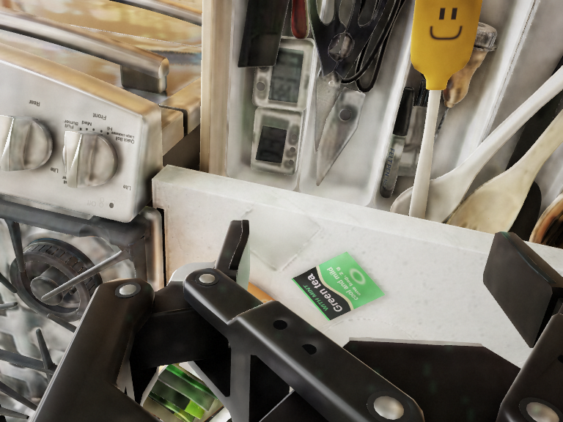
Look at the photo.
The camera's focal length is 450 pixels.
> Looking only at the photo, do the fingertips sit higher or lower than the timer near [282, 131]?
lower
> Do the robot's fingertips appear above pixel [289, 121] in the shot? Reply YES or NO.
NO
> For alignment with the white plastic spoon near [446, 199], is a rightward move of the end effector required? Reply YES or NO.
YES
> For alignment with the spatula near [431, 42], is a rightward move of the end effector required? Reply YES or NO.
YES
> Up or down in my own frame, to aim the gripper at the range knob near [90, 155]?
down
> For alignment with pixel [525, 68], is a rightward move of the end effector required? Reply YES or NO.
YES
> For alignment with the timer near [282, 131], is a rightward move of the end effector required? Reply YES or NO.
NO
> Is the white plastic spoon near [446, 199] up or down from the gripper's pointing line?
down
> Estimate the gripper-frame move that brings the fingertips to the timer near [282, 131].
left 1.5 inches, down 2.0 inches, forward 15.0 inches
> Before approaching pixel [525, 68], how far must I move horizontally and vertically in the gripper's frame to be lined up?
right 8.6 inches, up 1.1 inches
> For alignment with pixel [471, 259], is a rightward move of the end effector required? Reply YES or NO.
YES
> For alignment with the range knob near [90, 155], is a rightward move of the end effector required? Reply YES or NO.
NO
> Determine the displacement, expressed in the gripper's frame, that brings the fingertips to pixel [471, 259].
right 5.6 inches, down 5.1 inches, forward 8.4 inches
